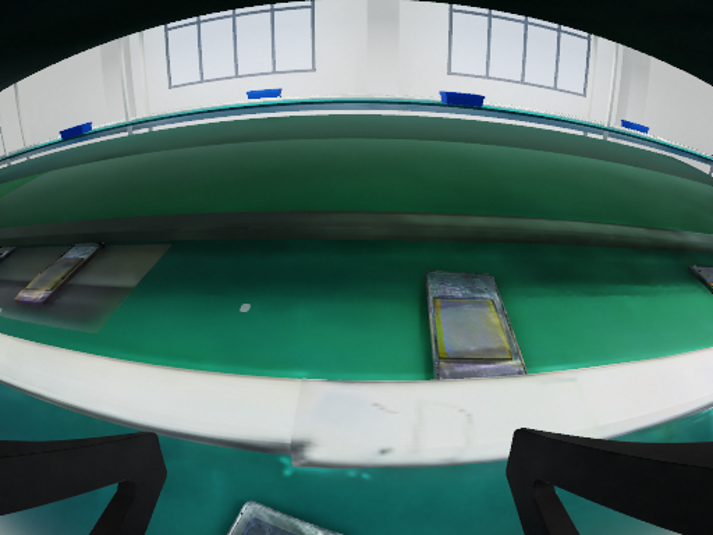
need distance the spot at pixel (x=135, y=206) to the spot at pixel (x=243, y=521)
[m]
roughly 0.667 m
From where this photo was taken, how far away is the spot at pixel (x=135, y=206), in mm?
roughly 625 mm
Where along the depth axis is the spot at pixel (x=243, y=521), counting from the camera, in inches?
roughly 6.4 in
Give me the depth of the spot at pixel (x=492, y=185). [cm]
roughly 70.2 cm
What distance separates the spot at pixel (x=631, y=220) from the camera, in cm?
roughly 57.5 cm
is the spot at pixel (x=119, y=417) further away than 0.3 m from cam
no
